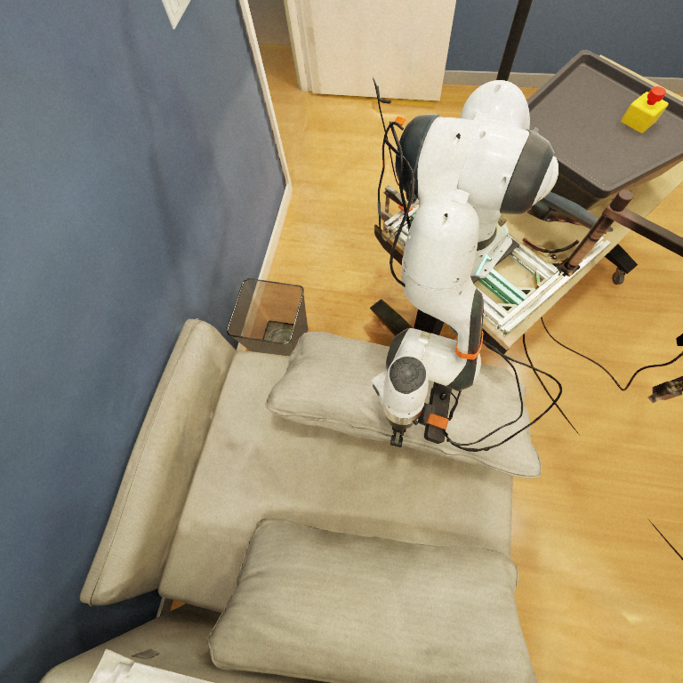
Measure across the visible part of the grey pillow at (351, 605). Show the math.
True span ≈ 66.0 cm
Endpoints: (234, 591), (520, 626)
Span in the image = √((520 - 234)² + (626 - 591)²) = 288 px
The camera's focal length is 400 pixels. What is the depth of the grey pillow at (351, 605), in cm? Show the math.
Depth = focal length · true span / span in the image = 400 · 66.0 / 288 = 91.7 cm
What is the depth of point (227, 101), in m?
1.488
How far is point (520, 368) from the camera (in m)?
1.807
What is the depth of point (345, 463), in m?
1.260
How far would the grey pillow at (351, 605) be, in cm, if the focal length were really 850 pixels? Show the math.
Depth = focal length · true span / span in the image = 850 · 66.0 / 288 = 194.8 cm
